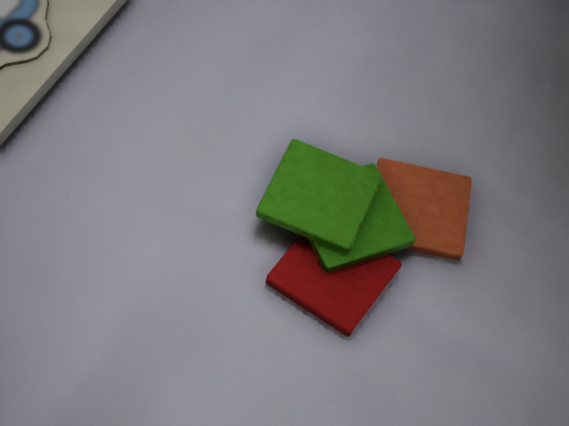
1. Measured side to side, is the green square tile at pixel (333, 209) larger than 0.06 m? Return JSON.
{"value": false}
